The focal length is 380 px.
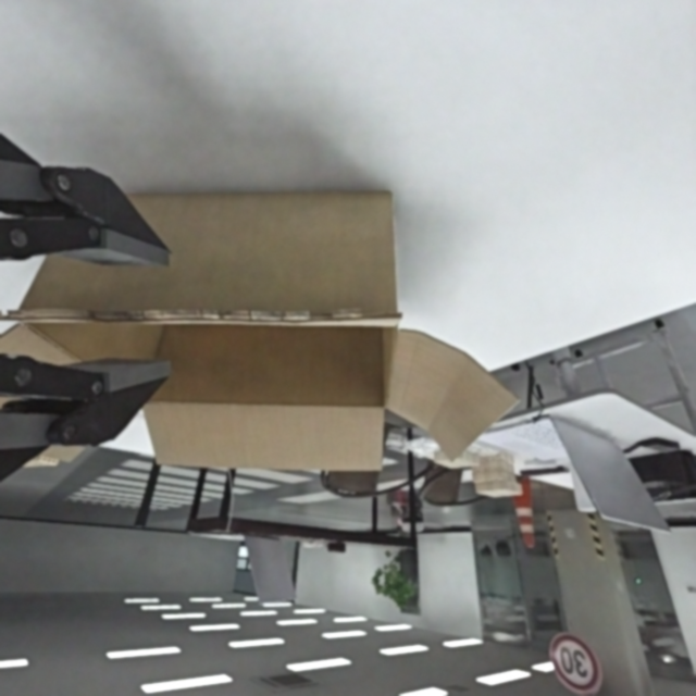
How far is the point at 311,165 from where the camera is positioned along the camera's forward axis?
0.783 feet

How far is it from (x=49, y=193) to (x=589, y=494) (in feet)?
3.134

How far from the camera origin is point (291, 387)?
33.7 cm

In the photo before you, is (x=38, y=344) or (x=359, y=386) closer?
(x=38, y=344)

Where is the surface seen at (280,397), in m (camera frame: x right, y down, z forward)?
(-0.059, 0.043, 0.334)

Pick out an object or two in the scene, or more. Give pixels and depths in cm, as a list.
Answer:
- laptop [621, 485]: 90.8 cm
- chair [333, 482]: 176.8 cm

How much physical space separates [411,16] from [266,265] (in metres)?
0.137

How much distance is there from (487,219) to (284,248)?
0.146m

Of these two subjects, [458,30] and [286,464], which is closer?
[458,30]

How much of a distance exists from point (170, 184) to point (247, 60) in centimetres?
10.1

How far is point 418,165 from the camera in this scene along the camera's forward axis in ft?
0.774

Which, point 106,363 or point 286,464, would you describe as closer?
point 106,363

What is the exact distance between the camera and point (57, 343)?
9.67 inches

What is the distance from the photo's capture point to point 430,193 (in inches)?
9.96

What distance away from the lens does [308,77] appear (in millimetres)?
195

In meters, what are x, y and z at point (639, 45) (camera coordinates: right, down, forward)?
(0.135, -0.140, 0.177)

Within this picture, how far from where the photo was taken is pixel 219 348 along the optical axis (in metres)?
0.358

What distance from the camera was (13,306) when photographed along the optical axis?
0.395 m
